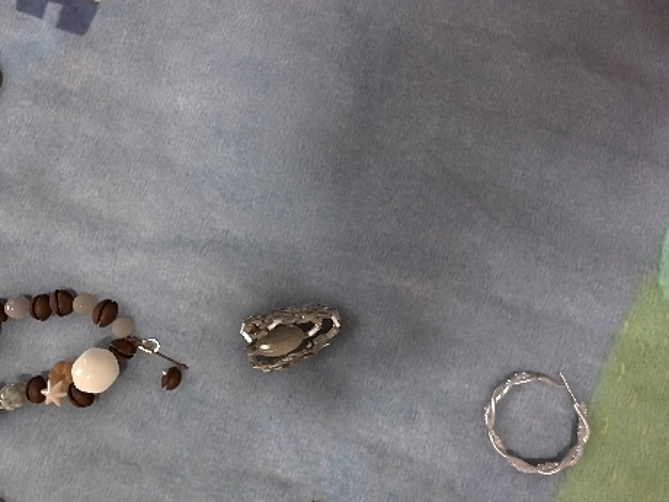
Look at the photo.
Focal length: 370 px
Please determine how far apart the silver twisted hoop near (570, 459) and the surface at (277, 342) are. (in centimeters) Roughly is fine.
13 centimeters
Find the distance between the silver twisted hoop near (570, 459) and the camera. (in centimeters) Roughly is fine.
17 centimeters
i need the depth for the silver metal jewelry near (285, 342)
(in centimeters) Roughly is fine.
15 centimeters
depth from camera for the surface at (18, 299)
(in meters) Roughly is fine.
0.14 meters
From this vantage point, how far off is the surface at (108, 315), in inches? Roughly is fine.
6 inches
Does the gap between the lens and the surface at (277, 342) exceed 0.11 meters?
Yep
